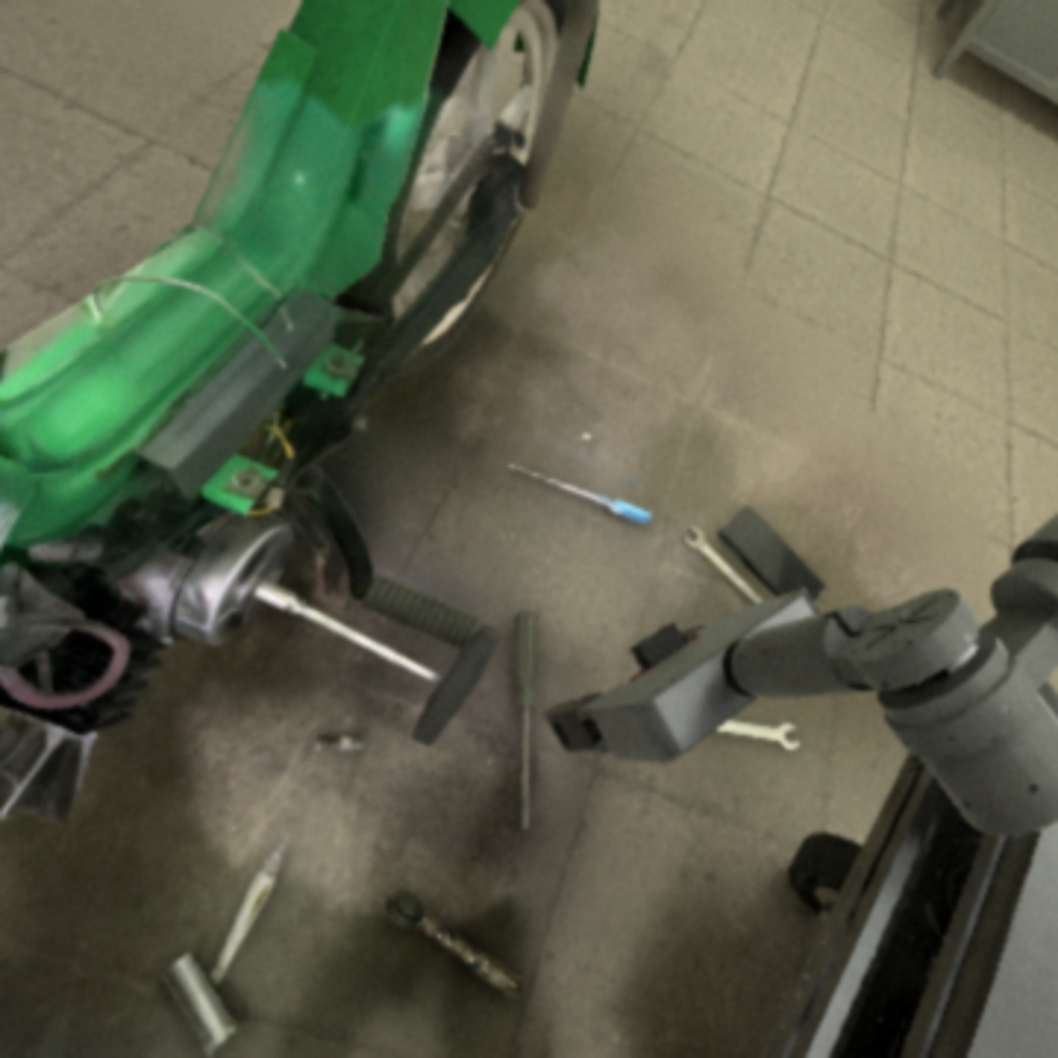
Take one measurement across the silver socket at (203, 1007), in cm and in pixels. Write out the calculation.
Actual span ≈ 7.6 cm
Edges: (177, 961), (224, 1042)
Apparent span = √((224 − 177)² + (1042 − 961)²) = 94 px
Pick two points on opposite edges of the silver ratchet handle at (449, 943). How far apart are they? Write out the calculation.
Actual span ≈ 15.4 cm
Edges: (388, 894), (514, 996)
Apparent span = √((514 − 388)² + (996 − 894)²) = 162 px
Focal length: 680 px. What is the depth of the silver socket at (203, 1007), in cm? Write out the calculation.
Depth = focal length × actual span / apparent span = 680 × 7.6 / 94 = 55.0 cm
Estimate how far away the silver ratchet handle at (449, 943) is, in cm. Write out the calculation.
Depth = focal length × actual span / apparent span = 680 × 15.4 / 162 = 64.6 cm
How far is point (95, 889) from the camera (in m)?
0.595
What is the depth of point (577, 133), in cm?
128.2
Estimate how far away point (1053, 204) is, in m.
1.807
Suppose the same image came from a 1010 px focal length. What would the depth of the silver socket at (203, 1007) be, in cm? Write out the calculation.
Depth = focal length × actual span / apparent span = 1010 × 7.6 / 94 = 81.7 cm
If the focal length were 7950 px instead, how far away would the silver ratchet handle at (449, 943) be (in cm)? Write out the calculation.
Depth = focal length × actual span / apparent span = 7950 × 15.4 / 162 = 755.7 cm
